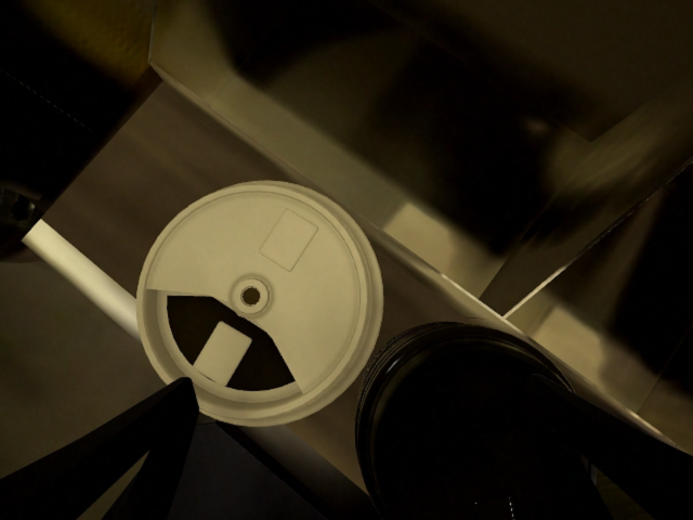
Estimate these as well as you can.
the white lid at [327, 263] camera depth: 0.125 m
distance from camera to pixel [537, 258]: 0.162 m
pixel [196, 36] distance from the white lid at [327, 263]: 0.150 m
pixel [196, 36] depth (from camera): 0.185 m
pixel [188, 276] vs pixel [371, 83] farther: pixel [371, 83]
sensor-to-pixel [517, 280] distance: 0.166 m
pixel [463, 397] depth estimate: 0.145 m
